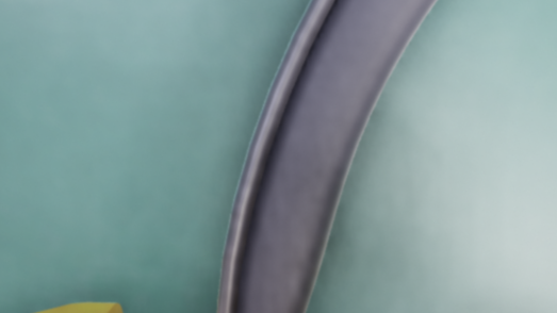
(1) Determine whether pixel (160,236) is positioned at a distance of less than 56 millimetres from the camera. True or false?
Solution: False
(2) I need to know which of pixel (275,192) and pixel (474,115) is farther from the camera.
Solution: Pixel (474,115)
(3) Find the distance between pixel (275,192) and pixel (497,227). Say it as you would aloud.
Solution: Forty-five millimetres
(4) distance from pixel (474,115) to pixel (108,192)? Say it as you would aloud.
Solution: Fifty-six millimetres
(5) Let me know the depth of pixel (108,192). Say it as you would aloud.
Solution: One hundred fifteen millimetres
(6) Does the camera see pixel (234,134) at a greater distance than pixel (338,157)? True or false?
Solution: True
